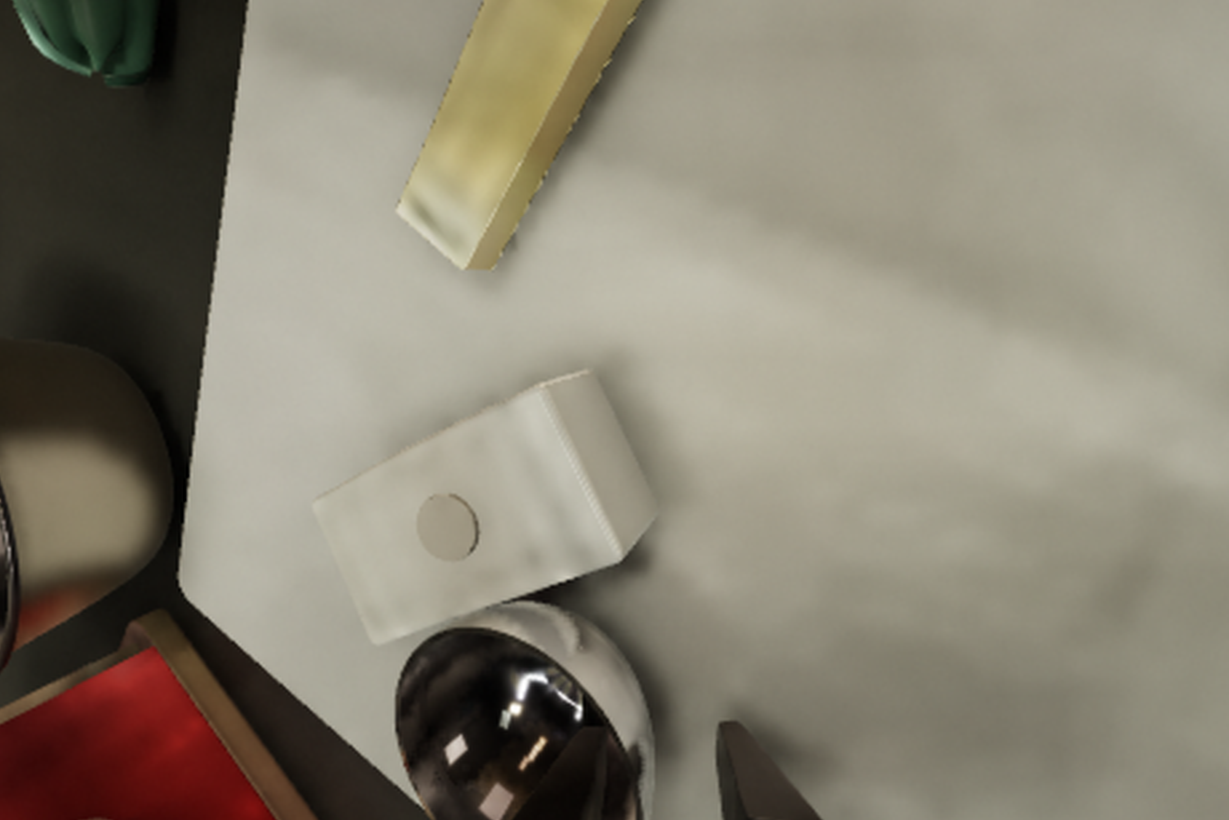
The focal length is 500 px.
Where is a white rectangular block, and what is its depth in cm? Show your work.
Pixel: (492, 506)
Edge pixels: (449, 427), (524, 595)
Size in the image = √((524 − 449)² + (595 − 427)²) = 184 px
Actual size ≈ 3.8 cm
Depth = focal length × actual size ÷ size in the image = 500 × 3.8 ÷ 184 = 10.3 cm
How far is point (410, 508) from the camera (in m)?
0.11
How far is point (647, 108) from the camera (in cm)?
10.6
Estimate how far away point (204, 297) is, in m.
0.18
